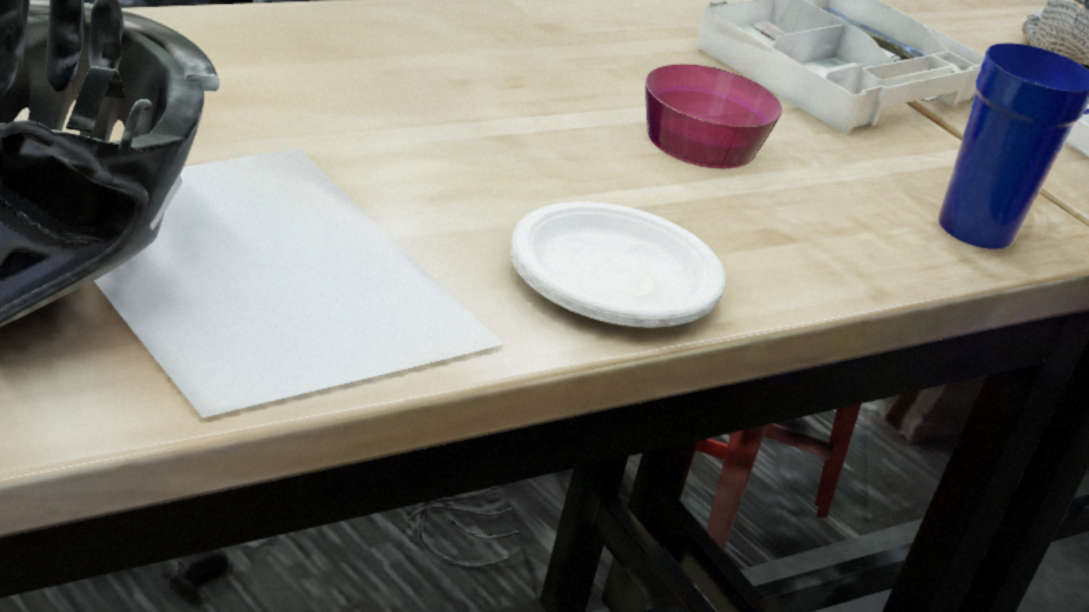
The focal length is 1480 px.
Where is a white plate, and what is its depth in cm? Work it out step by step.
Location: (581, 251)
Edges: (511, 238), (723, 291)
Apparent span = √((723 - 511)² + (291 - 238)²) = 219 px
Actual span ≈ 15.3 cm
Depth = focal length · actual span / apparent span = 1480 · 15.3 / 219 = 103.4 cm
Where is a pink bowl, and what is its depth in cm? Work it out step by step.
Location: (705, 133)
Edges: (645, 101), (770, 132)
Apparent span = √((770 - 645)² + (132 - 101)²) = 129 px
Actual span ≈ 10.8 cm
Depth = focal length · actual span / apparent span = 1480 · 10.8 / 129 = 123.9 cm
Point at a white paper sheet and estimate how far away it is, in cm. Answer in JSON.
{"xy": [276, 270], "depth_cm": 100.0}
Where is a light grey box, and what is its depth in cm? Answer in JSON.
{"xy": [874, 80], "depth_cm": 138.2}
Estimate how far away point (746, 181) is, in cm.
124.4
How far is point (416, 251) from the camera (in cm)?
105.7
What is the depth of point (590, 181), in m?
1.194
